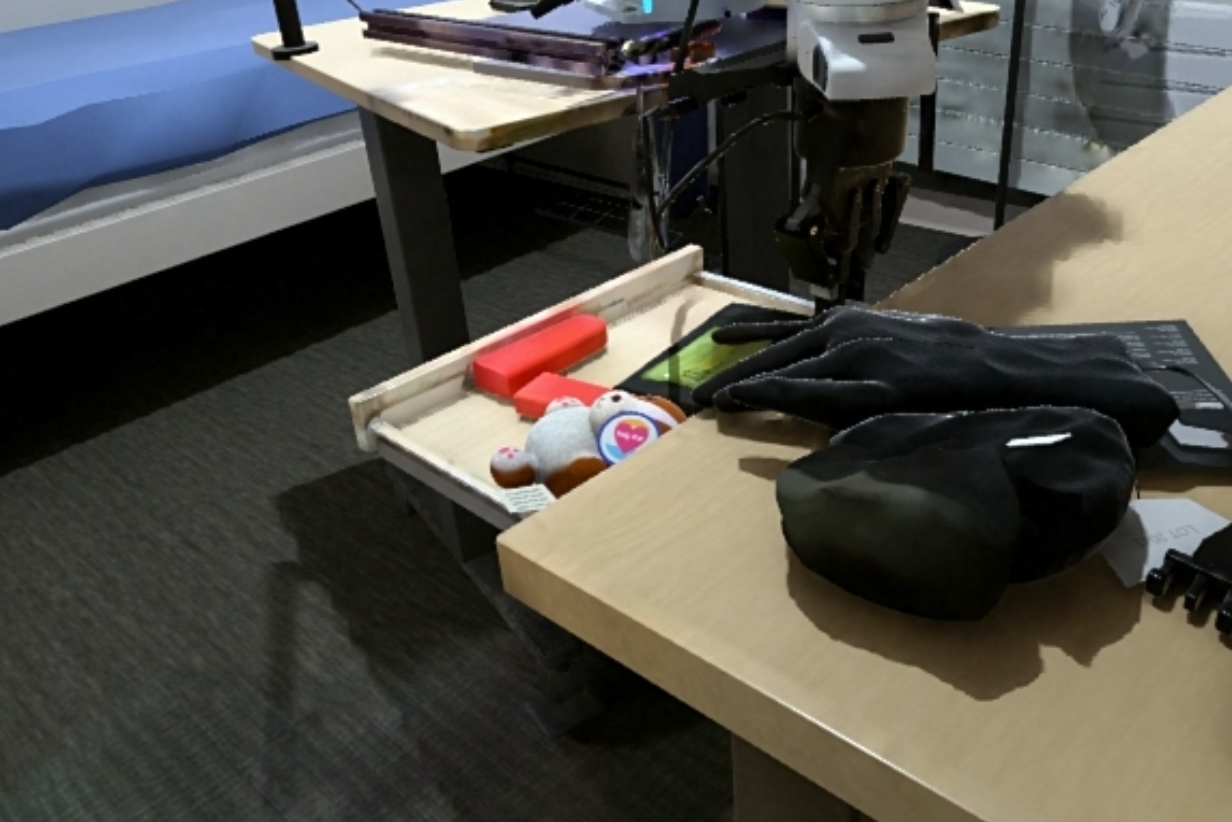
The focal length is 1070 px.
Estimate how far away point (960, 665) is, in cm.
40.1
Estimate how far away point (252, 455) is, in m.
2.12
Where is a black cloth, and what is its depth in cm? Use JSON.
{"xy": [987, 511], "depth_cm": 39.5}
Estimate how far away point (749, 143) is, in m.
1.54
